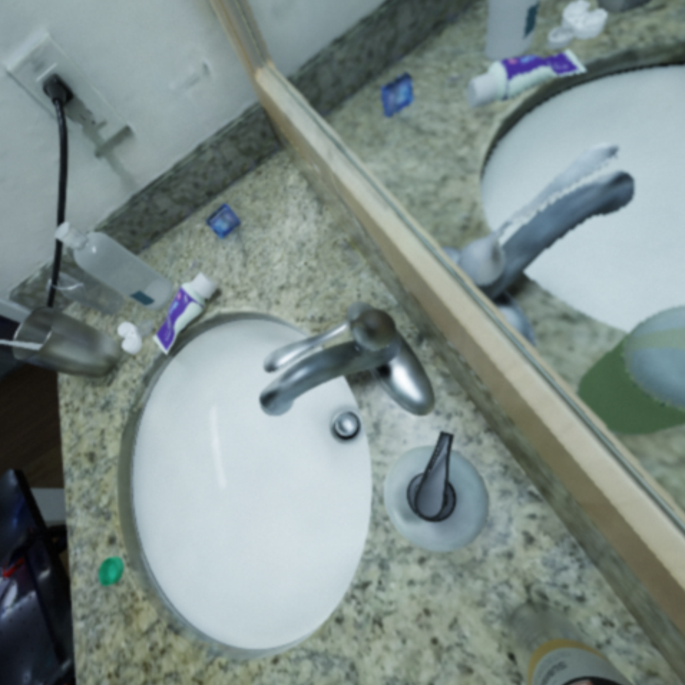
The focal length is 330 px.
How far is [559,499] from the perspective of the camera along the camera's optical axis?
0.25 meters

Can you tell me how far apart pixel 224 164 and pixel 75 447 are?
51.5 centimetres

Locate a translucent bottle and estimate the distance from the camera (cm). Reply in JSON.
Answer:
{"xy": [141, 287], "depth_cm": 49.0}

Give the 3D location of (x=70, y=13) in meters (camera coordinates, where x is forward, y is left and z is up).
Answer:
(0.388, 0.312, 0.369)

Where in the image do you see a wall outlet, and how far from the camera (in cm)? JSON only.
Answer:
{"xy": [99, 125], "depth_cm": 46.2}

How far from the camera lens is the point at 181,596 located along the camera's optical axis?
1.241 feet

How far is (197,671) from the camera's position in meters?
0.30

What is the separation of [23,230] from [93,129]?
0.20m

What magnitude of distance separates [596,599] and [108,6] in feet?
2.51

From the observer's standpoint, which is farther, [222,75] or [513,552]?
[222,75]

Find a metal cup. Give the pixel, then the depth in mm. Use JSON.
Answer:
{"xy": [65, 353], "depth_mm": 433}

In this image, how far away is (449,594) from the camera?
278 millimetres

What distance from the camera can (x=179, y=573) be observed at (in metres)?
0.41

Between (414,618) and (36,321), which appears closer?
(414,618)

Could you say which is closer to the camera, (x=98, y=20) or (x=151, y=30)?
(x=98, y=20)

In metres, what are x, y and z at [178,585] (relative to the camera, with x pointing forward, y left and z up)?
(0.391, 0.217, -0.321)

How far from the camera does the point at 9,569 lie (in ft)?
1.70

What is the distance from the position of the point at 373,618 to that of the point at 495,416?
21.5 centimetres

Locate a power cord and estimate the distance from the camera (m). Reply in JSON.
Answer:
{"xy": [62, 145], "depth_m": 0.396}

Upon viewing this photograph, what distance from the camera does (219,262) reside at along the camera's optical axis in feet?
1.75

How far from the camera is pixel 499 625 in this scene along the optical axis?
0.26 meters
